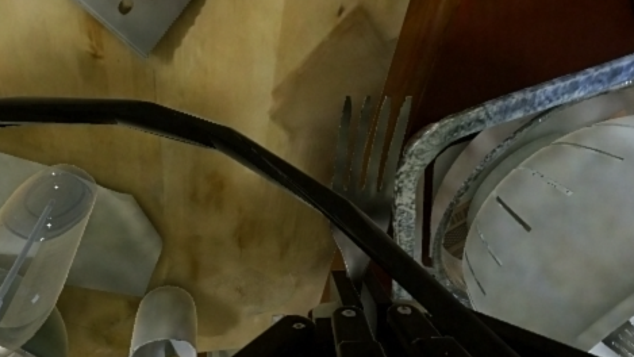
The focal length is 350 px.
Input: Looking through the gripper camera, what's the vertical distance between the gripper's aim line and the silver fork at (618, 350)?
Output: 11.0 centimeters down
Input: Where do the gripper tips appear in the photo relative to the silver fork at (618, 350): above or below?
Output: above
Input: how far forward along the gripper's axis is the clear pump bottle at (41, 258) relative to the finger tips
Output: 10.7 centimeters
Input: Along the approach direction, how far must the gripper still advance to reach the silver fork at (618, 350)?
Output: 9.6 centimeters
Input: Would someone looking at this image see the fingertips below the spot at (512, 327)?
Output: no
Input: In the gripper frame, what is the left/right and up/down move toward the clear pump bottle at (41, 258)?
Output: 21.7 centimeters left / 2.5 centimeters down
